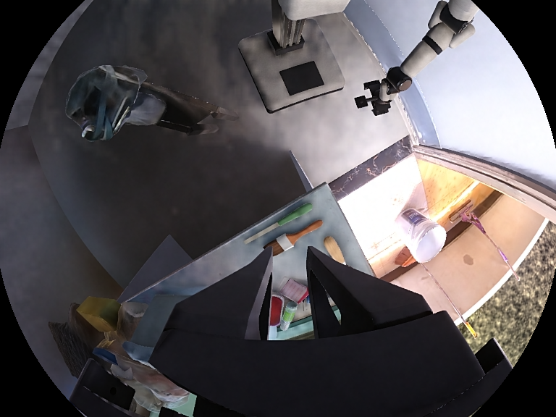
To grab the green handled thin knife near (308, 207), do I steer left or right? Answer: right
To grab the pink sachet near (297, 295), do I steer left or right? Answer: right
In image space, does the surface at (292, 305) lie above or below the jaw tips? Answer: below
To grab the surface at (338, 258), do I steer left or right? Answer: right
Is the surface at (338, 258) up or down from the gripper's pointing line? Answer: down
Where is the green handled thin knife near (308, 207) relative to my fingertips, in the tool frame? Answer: right by 0.051 m / down by 0.075 m / forward by 0.256 m
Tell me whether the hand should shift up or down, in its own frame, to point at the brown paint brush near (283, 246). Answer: down
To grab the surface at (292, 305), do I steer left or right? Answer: right
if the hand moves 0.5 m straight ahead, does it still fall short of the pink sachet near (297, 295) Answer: no
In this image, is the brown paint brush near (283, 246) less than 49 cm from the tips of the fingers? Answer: yes
